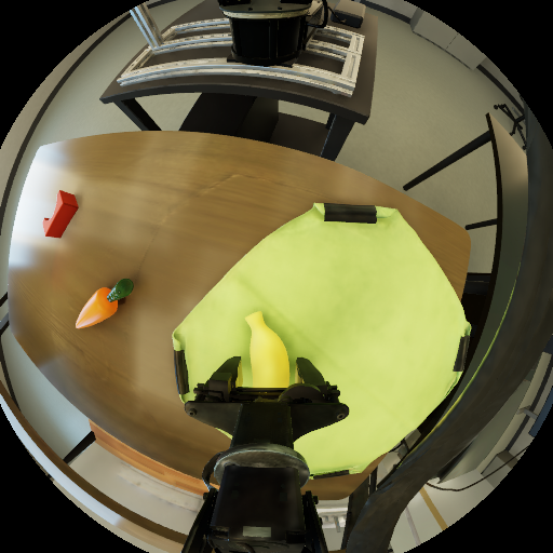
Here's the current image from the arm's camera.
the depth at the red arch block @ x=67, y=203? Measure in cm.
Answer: The distance between the lens and the red arch block @ x=67, y=203 is 15.6 centimeters.
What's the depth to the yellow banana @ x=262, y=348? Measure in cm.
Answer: The depth of the yellow banana @ x=262, y=348 is 15.4 centimeters.
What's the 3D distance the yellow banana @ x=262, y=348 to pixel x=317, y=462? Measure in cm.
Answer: Measured in 3D, the distance from the yellow banana @ x=262, y=348 to pixel x=317, y=462 is 18.9 centimeters.
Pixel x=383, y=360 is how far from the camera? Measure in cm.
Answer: Pixel x=383, y=360 appears at a camera distance of 17.9 centimeters.
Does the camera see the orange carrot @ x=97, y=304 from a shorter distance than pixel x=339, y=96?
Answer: Yes.
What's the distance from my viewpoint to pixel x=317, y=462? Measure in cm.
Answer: The z-distance from the camera to pixel x=317, y=462 is 18.4 centimeters.
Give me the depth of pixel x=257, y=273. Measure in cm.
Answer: Pixel x=257, y=273 has a depth from the camera of 17.7 centimeters.
